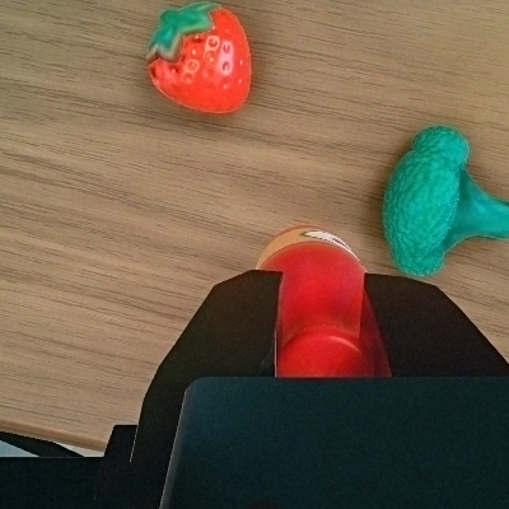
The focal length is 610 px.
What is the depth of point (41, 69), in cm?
24.8
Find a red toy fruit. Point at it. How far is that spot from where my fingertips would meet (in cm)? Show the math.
Where the fingertips would meet: pixel (319, 324), depth ≈ 11.5 cm
Red toy fruit: pixel (215, 64), depth ≈ 21.1 cm
Forward = object depth − fingertip depth = 21.1 − 11.5 = 9.6 cm
Right of the fingertips ≈ -3.1 cm
Down from the fingertips ≈ -7.9 cm
Total distance = √(forward² + right² + down²) = √(9.6² + (-3.1)² + (-7.9)²) = 12.8 cm
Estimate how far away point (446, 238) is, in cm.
24.2
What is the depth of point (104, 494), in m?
0.072
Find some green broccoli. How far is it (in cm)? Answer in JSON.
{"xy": [425, 215], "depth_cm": 22.6}
